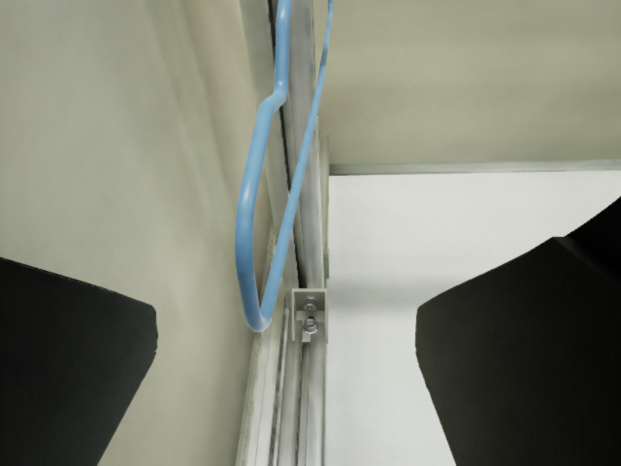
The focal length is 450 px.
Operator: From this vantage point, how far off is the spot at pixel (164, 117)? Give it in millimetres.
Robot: 281 mm from the camera.
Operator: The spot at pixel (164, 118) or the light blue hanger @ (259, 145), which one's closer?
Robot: The light blue hanger @ (259, 145) is nearer the lens.
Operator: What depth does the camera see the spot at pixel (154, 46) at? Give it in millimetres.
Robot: It's about 268 mm away.
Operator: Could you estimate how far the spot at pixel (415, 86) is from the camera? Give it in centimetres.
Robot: Somewhere near 66 cm.
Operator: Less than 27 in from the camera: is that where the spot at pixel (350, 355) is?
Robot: Yes.
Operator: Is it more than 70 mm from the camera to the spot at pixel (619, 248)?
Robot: No.
